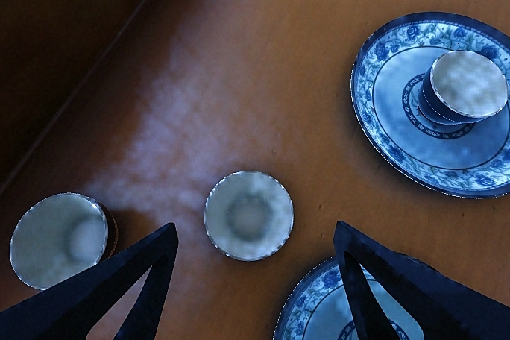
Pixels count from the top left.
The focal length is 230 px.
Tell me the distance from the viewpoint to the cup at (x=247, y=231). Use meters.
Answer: Maybe 0.179 meters.
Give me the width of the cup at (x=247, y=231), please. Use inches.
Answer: Maybe 2.4 inches.
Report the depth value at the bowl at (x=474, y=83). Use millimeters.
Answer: I'd say 195 millimeters.
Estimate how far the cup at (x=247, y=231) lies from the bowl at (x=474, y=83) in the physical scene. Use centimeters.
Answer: ~23.0 centimeters
